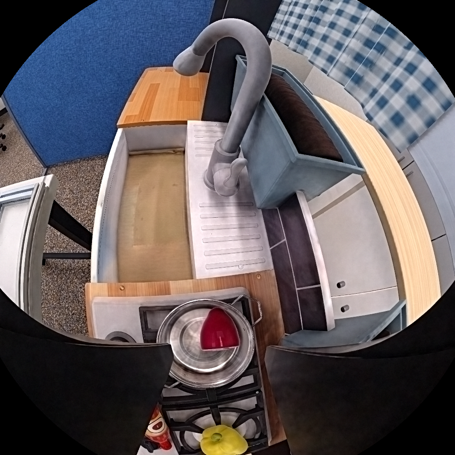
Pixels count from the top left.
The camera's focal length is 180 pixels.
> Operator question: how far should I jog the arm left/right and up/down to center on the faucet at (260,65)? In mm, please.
35 right, 204 up
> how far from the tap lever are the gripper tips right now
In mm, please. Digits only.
189
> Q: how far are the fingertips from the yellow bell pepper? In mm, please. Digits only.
175
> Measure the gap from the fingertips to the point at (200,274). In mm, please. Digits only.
156
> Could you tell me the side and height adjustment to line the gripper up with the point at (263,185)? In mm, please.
46 right, 95 up
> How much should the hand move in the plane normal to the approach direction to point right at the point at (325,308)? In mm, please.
103 right, 27 down
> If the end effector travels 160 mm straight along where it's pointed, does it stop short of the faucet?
no
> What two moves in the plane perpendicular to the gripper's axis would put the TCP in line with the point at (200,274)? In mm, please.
31 left, 19 down
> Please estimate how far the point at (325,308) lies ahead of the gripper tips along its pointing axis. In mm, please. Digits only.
70
